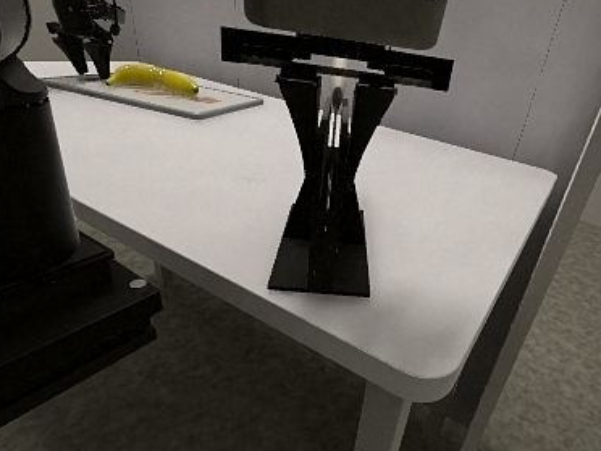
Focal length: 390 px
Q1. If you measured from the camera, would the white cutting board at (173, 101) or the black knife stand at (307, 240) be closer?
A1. the black knife stand

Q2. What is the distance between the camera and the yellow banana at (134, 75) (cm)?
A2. 89.3 cm

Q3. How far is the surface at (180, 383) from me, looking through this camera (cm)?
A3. 113.9 cm

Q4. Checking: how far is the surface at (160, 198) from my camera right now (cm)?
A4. 44.7 cm

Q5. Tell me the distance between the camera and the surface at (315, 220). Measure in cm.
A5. 27.4 cm

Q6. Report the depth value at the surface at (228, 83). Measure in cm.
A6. 112.0 cm

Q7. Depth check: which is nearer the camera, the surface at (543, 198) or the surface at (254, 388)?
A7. the surface at (543, 198)

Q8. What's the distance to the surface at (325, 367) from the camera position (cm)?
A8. 118.5 cm

